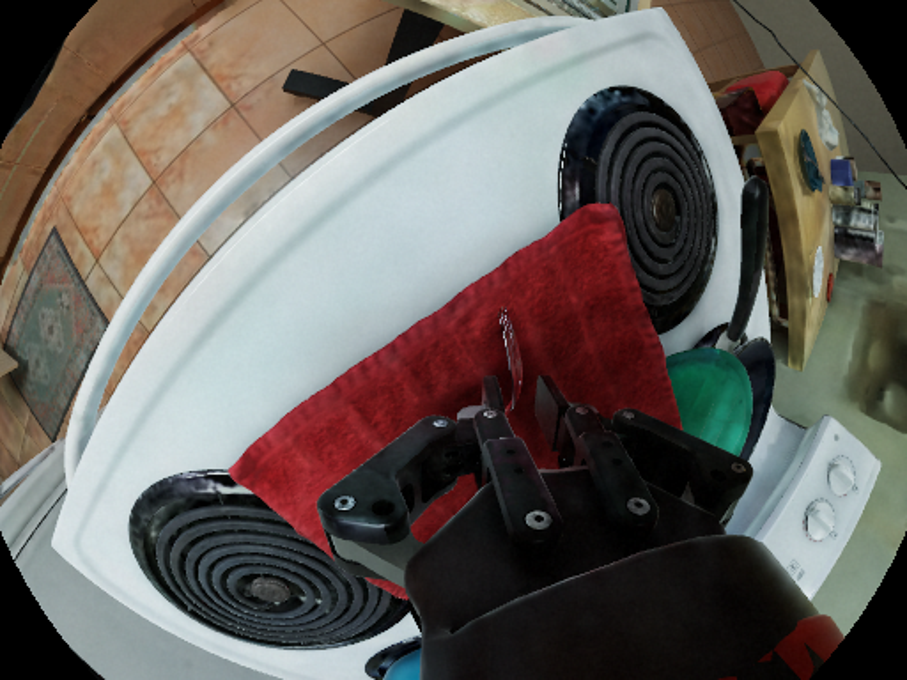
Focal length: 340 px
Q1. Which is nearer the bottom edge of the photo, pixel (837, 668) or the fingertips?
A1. pixel (837, 668)

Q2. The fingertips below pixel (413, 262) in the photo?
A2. yes

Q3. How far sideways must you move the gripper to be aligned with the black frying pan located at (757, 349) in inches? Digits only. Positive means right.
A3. +11.2

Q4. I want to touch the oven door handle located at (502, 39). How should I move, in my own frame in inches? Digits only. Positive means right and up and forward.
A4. +0.4, +10.0, +4.2

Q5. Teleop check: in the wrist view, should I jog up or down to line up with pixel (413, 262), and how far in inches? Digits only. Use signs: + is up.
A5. +2.5

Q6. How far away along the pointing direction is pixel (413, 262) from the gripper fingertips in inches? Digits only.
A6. 0.6

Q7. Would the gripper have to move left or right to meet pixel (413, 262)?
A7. left

